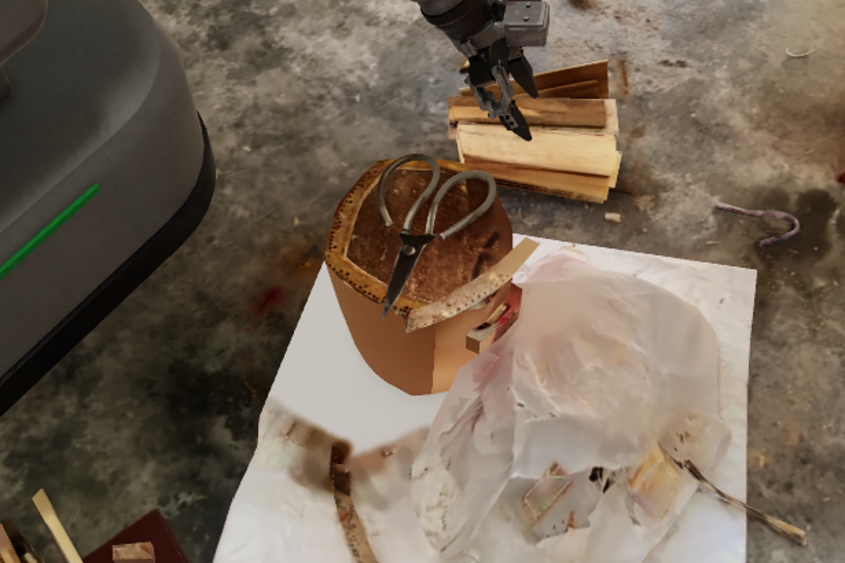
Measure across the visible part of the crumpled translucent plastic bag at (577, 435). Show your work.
True size: about 26.6 cm
Edge pixels: (456, 376), (694, 492)
Size in pixels = sqrt((694 - 456)^2 + (492 - 376)^2) = 265 px
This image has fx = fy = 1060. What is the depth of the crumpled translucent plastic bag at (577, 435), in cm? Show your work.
Depth = focal length * true size / size in pixels = 1060 * 26.6 / 265 = 106.4 cm
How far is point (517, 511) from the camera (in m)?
1.032
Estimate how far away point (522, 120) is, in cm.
117.2
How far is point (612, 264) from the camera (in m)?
1.227
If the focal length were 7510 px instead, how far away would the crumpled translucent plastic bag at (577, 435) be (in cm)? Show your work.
Depth = focal length * true size / size in pixels = 7510 * 26.6 / 265 = 753.8 cm
